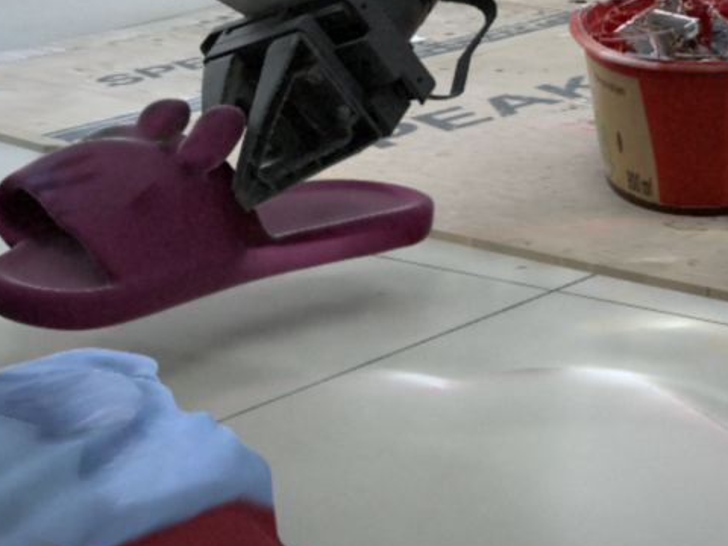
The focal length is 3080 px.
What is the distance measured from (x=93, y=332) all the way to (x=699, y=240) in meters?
0.307

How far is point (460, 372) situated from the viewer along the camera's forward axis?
131.6 centimetres

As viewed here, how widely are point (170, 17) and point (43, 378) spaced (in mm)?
1016

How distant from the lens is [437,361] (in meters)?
1.331

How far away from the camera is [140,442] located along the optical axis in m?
1.066

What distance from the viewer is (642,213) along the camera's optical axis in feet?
5.064

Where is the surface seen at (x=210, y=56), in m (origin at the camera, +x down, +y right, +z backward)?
(-0.098, -0.070, -1.393)

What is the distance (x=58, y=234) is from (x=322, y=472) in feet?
0.764

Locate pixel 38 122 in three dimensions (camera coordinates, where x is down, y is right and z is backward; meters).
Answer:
(-0.087, -0.187, -1.771)

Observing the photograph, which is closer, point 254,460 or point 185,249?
point 254,460

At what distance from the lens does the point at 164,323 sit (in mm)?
1396

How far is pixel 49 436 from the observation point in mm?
1062

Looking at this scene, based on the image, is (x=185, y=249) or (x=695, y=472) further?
(x=185, y=249)

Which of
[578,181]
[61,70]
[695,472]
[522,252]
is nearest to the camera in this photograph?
[695,472]

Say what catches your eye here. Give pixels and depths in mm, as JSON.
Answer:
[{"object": "slipper", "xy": [109, 251], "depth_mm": 1300}]

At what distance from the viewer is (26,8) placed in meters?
2.131

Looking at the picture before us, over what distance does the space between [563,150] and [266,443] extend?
484 mm

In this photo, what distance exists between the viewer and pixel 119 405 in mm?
1074
